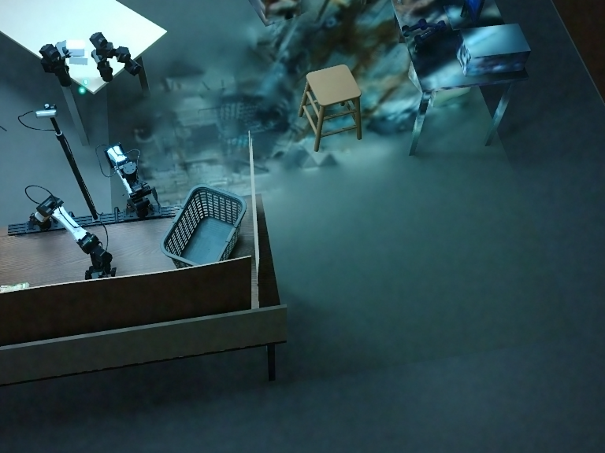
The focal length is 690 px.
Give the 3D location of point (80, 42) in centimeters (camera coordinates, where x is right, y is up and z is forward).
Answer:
(-126.5, 104.9, 395.5)

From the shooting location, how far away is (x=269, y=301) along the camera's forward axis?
3467 mm

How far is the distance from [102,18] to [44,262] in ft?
5.834

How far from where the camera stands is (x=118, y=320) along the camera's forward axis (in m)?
2.952

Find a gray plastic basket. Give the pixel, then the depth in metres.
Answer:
[214,247], 3.584 metres

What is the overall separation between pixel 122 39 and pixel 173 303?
7.190 ft

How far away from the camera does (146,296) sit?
2799 mm

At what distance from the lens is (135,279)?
8.724ft

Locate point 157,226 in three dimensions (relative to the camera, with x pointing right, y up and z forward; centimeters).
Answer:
(-76.6, 0.2, 367.1)

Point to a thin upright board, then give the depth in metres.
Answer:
[257,241], 2.744 metres

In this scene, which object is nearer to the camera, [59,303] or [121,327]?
[59,303]

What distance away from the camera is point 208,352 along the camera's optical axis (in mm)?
3322

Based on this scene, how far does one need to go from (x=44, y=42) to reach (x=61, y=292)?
7.522ft

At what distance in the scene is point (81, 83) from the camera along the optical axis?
417.4 cm

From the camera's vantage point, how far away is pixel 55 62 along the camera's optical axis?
400.1 centimetres

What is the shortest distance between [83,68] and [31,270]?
1387 millimetres

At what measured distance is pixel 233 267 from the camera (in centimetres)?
273.3

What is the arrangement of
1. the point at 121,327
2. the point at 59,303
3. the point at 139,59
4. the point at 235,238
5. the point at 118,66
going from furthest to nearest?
the point at 139,59 → the point at 118,66 → the point at 235,238 → the point at 121,327 → the point at 59,303

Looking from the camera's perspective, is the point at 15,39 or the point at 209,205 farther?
the point at 15,39
